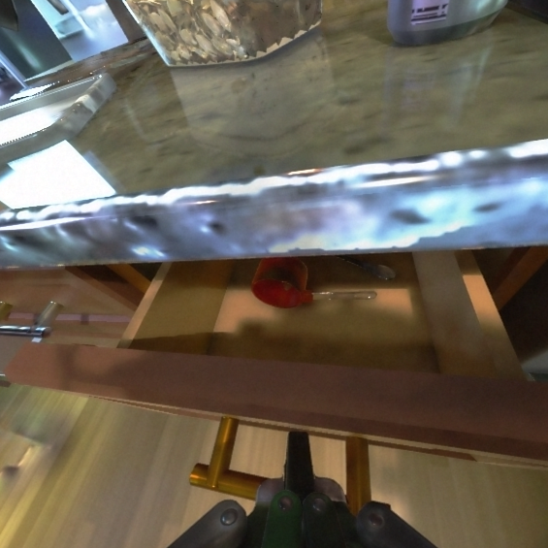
Q1. Which has the larger distance to the camera, the surface at <510, 229> or the surface at <226, 44>?
A1. The surface at <226, 44> lies farther out.

Q2. need distance the red measuring cup near <284, 269> to the surface at <338, 415>
A2. They're about 5.8 in apart.

Q3. Which one is more distant from the lens: the surface at <140, 54> or the surface at <375, 107>?
A3. The more distant is the surface at <140, 54>.

Q4. How far does the camera sit from the red measuring cup near <284, 269>?
A4. I'd say 8.9 in.

Q5. Distance between the surface at <510, 229> and the surface at <226, 44> please
A5. ~8.4 in

Q6. The surface at <252, 86> — depth?
A6. Approximately 5.4 in.

Q7. Estimate, in the real 3D scene, the distance from the surface at <252, 86> to the surface at <140, 54>.
A7. I get 11.1 in.

